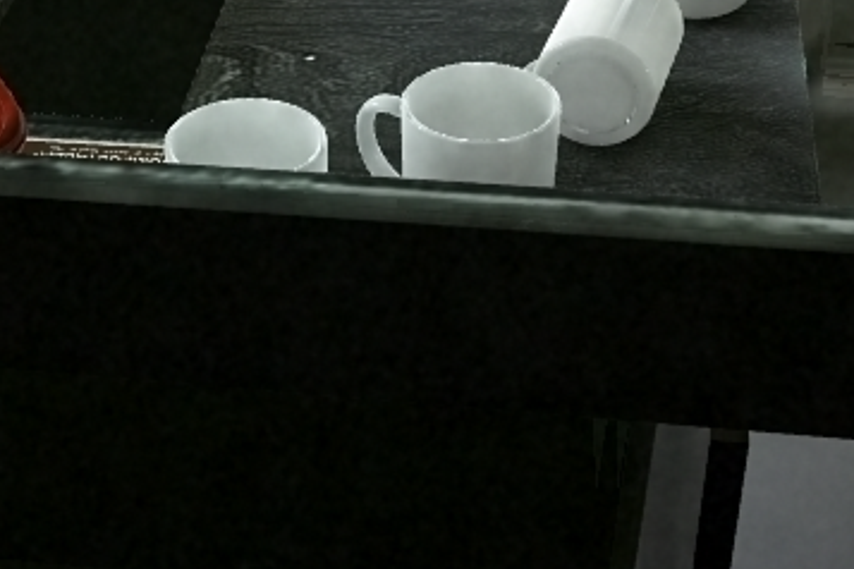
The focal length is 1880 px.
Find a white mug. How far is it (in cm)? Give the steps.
Pixel: (606, 51)
Opposite edges: (557, 24), (660, 90)
Span in pixels = √((660 − 557)² + (90 − 24)²) = 122 px
Physical span ≈ 6.9 cm
Distance = focal length × physical span ÷ span in pixels = 1880 × 6.9 ÷ 122 = 106.3 cm
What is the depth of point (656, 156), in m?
1.05
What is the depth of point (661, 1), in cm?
106.5
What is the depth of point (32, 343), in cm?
89.8
